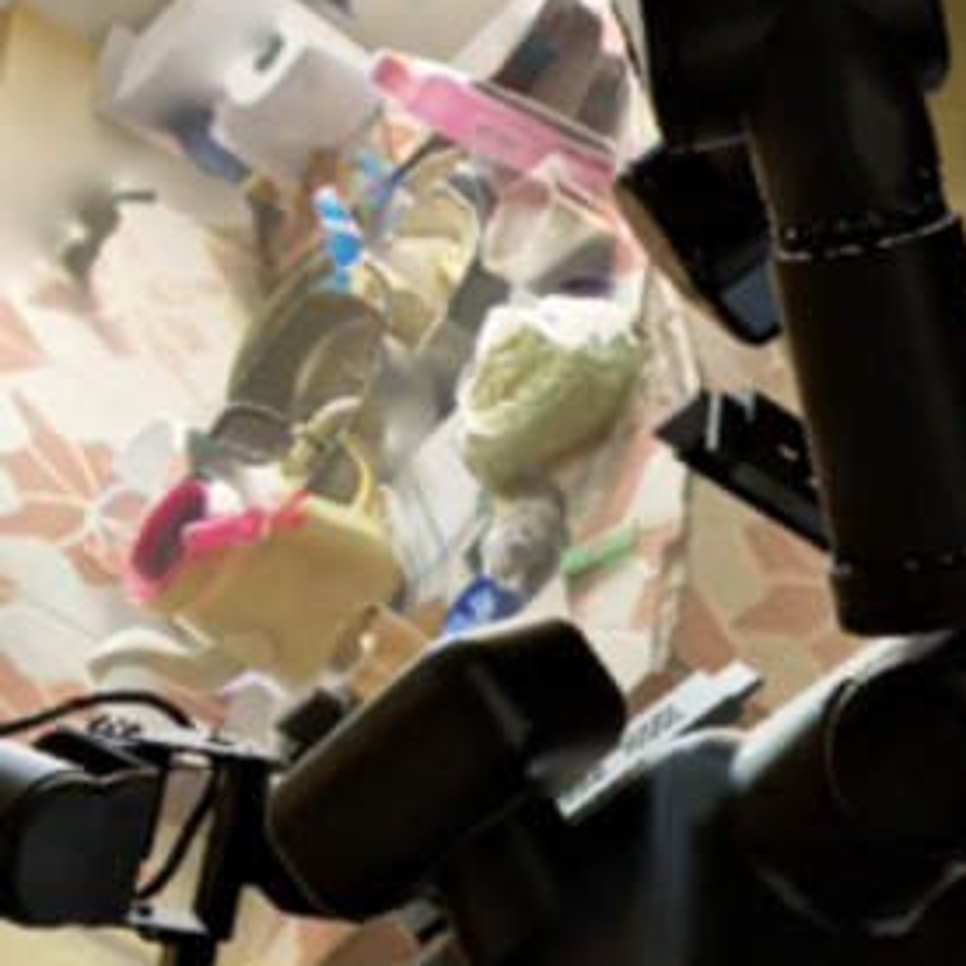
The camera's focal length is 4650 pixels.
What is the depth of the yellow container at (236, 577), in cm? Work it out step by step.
Actual size ≈ 21.0 cm
Edges: (229, 688), (249, 403)
Size in pixels = √((249 − 229)² + (688 − 403)²) = 286 px
Distance = focal length × actual size / size in pixels = 4650 × 21.0 / 286 = 341.4 cm
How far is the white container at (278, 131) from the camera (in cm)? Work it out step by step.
Actual size ≈ 24.0 cm
Edges: (154, 22), (388, 195)
Size in pixels = √((388 − 154)² + (195 − 22)²) = 291 px
Distance = focal length × actual size / size in pixels = 4650 × 24.0 / 291 = 383.5 cm
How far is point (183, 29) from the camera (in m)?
3.741
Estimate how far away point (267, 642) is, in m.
3.410
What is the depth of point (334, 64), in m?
3.830
